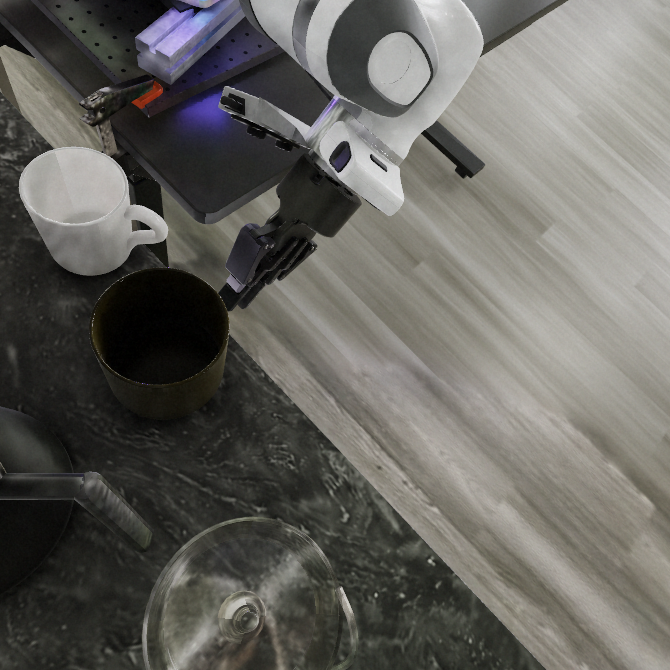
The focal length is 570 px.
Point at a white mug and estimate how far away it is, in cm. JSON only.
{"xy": [77, 238], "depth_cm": 42.8}
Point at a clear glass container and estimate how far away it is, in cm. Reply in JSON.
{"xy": [247, 586], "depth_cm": 42.0}
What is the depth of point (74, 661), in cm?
37.6
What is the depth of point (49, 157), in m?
0.435
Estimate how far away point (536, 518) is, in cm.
144.5
